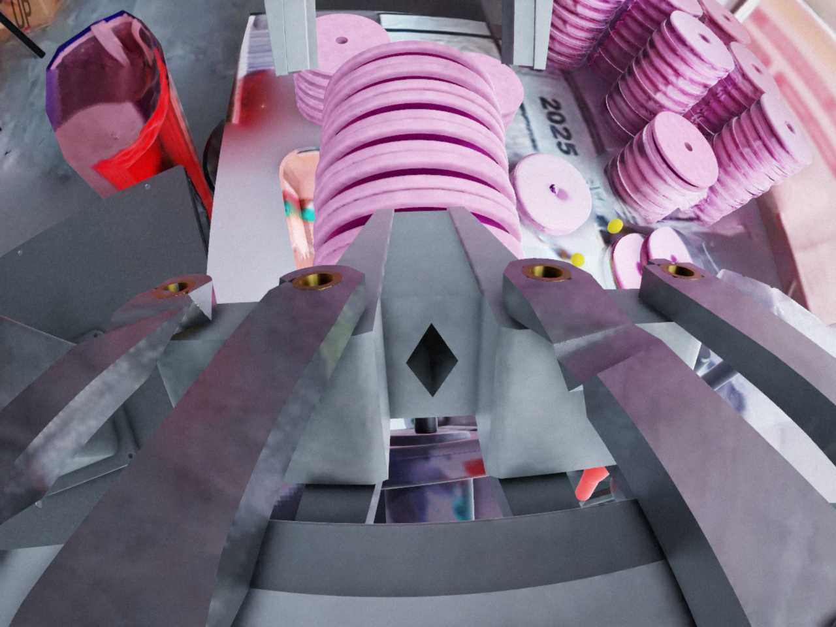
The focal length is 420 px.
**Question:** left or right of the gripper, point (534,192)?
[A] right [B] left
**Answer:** A

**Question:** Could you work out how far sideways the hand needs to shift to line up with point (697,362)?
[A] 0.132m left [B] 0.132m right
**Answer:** B

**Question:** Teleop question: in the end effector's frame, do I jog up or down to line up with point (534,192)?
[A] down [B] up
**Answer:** A

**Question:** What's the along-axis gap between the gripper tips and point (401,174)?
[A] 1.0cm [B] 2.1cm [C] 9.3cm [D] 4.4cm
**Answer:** D

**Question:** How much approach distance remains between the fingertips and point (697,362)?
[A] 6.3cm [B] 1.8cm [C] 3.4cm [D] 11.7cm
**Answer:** C

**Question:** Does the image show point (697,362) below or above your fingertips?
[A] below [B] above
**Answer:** A

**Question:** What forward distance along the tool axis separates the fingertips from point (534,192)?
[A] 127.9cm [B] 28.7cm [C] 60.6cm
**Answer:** B

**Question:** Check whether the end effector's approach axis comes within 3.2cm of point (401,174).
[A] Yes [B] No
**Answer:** A

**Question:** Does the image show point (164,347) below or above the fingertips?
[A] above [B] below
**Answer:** B

